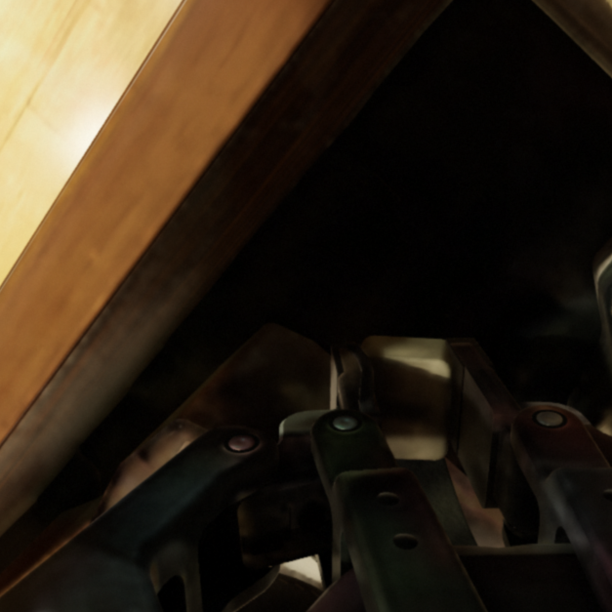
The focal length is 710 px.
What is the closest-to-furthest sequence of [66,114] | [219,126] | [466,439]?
[219,126], [466,439], [66,114]

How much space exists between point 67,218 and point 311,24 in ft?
0.149

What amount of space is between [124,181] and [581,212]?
0.492 ft

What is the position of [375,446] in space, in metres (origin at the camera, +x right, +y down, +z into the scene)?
(0.011, 0.023, 0.116)

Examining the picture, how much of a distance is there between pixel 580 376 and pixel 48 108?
1108mm

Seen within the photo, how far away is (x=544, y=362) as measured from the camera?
0.621ft

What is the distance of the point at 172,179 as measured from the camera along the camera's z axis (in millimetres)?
100

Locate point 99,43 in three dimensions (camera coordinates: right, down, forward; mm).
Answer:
(-313, -396, 1077)

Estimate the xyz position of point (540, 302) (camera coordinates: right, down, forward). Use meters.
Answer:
(0.065, -0.001, 0.201)

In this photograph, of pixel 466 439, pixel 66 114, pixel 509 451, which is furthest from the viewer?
pixel 66 114

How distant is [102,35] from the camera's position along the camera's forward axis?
1.072 meters

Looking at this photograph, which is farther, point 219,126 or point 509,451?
point 509,451

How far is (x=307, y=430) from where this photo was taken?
0.438 ft

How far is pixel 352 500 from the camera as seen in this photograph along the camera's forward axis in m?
0.095

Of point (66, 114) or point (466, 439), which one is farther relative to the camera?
point (66, 114)

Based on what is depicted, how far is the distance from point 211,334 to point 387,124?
97mm

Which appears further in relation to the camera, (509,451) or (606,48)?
(606,48)

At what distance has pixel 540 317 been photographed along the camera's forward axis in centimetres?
19.8

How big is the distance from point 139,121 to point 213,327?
0.166m

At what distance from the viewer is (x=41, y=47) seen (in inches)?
43.30

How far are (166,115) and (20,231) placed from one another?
1.221m

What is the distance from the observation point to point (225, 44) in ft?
0.301

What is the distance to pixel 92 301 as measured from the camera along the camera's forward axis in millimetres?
109
